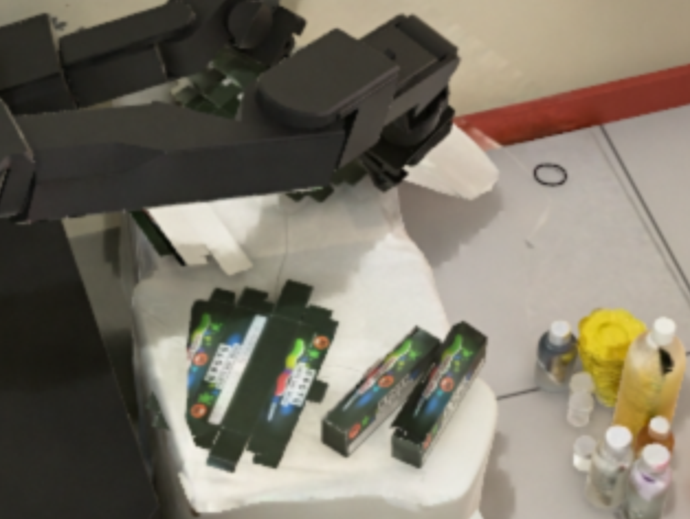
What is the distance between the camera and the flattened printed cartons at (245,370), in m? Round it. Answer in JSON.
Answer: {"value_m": 2.6}
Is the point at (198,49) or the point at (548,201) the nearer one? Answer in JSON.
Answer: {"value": "point at (198,49)"}
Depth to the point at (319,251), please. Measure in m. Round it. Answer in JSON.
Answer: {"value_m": 2.8}
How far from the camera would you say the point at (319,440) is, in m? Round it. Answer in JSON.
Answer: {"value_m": 2.6}
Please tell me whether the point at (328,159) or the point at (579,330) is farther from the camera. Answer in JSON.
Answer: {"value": "point at (579,330)"}
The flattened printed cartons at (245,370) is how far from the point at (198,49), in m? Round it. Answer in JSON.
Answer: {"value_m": 0.4}
